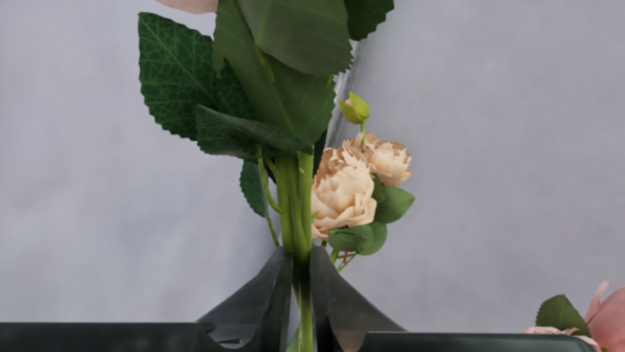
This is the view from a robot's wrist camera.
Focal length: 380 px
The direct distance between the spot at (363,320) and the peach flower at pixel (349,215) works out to 20.4 cm.
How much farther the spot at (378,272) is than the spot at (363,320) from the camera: 39.9 cm.
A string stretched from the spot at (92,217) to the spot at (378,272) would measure 32.7 cm.
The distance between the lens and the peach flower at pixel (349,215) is 28.0 cm.
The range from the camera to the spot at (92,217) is 28.4 cm.
